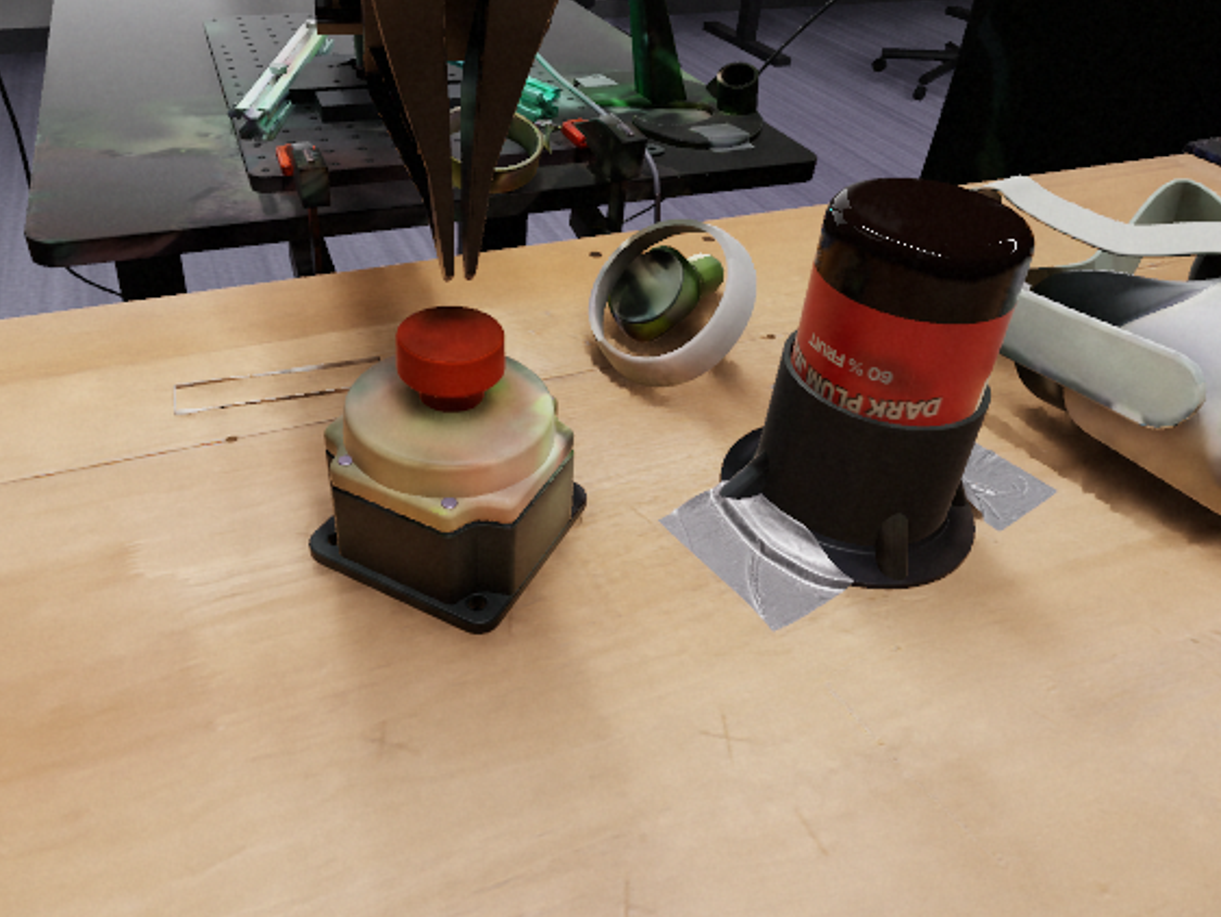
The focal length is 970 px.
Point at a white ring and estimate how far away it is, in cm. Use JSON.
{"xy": [637, 298], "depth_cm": 51.2}
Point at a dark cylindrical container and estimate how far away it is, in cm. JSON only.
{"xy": [924, 294], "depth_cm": 32.6}
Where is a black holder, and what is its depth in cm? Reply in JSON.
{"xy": [815, 466], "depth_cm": 37.6}
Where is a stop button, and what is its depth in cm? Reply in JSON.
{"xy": [450, 526], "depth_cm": 33.2}
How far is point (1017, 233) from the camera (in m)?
0.332
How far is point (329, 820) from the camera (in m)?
0.290
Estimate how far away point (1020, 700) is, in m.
0.336
